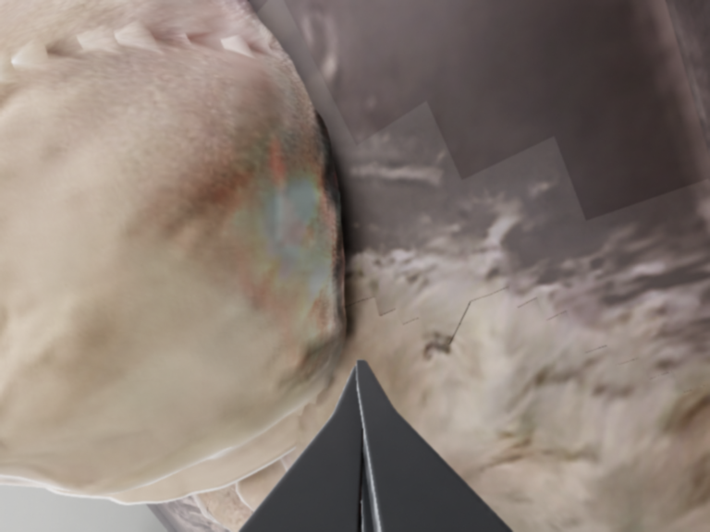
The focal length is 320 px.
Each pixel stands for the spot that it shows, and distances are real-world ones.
The estimated distance from the spot at <202, 392> to the spot at <509, 383> is 11.2 cm.
From where the picture was taken, the spot at <509, 383> is about 12.5 cm away.
Of the two, the spot at <181, 193> and the spot at <202, 392>, the one nearest the camera is the spot at <181, 193>.
